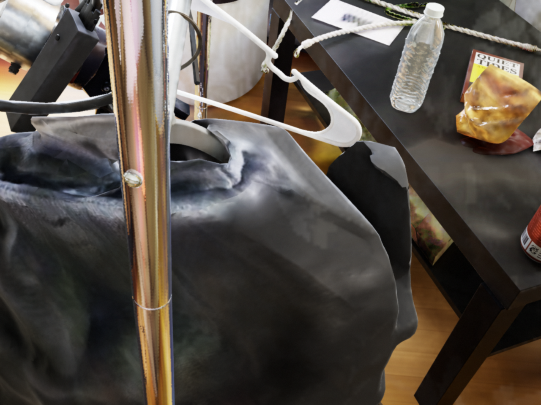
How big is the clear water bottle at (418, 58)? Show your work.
Physical size ≈ 19.7 cm
Edge pixels: (404, 111), (434, 2)
Size in the image = √((434 − 404)² + (111 − 2)²) = 113 px
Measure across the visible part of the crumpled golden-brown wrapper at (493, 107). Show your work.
Physical size ≈ 12.2 cm
Edge pixels: (470, 136), (518, 77)
Size in the image = √((518 − 470)² + (136 − 77)²) = 76 px
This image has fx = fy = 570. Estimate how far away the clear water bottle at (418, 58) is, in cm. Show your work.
Distance from the camera = focal length × physical size ÷ size in the image = 570 × 19.7 ÷ 113 = 99.4 cm
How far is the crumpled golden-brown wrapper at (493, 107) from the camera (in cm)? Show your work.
Distance from the camera = focal length × physical size ÷ size in the image = 570 × 12.2 ÷ 76 = 91.5 cm
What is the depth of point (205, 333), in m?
0.571
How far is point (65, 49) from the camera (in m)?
0.510
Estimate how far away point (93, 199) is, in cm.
43.3
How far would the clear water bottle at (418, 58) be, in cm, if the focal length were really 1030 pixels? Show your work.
Distance from the camera = focal length × physical size ÷ size in the image = 1030 × 19.7 ÷ 113 = 179.6 cm
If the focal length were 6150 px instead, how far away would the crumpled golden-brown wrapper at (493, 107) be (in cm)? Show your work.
Distance from the camera = focal length × physical size ÷ size in the image = 6150 × 12.2 ÷ 76 = 987.2 cm
